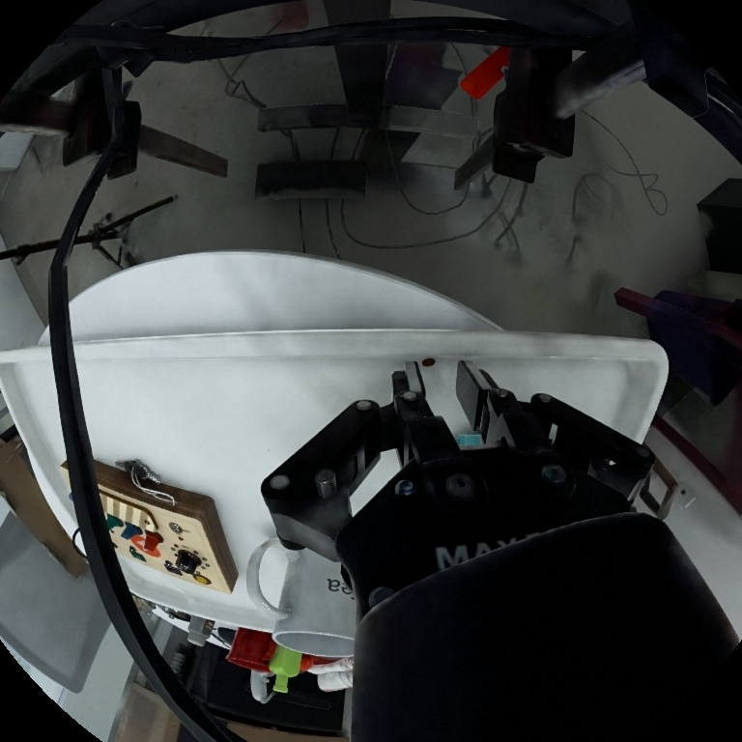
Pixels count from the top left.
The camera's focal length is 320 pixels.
finger-to-spot at pixel [629, 410] gap: 17.4 centimeters
the spot at pixel [116, 368] lateral offset from the gripper axis: 23.7 centimeters left
the spot at pixel [621, 369] left/right of gripper: Right
fingertips to the spot at pixel [116, 368] along approach axis: 2.1 centimeters
